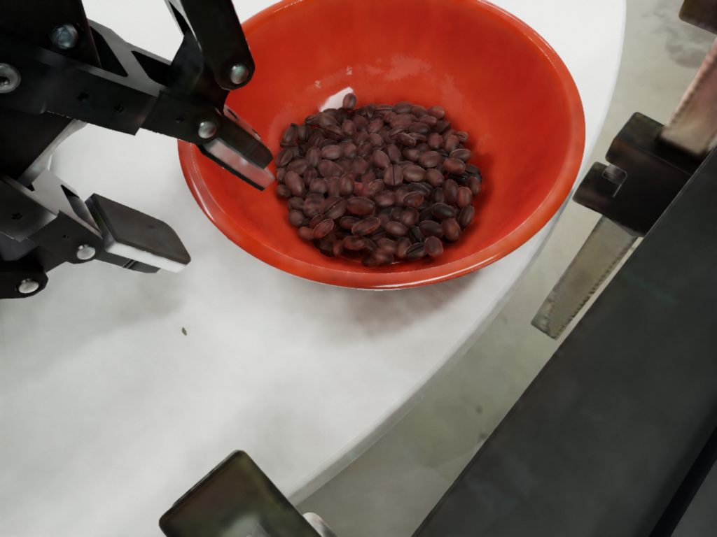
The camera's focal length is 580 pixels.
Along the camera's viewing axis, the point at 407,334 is 24.6 centimeters out.
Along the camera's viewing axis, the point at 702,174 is 17.1 centimeters out.
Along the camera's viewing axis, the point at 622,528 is 12.6 centimeters out.
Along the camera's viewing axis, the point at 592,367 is 14.4 centimeters out.
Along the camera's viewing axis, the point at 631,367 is 14.4 centimeters out.
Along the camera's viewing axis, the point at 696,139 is 20.6 centimeters out.
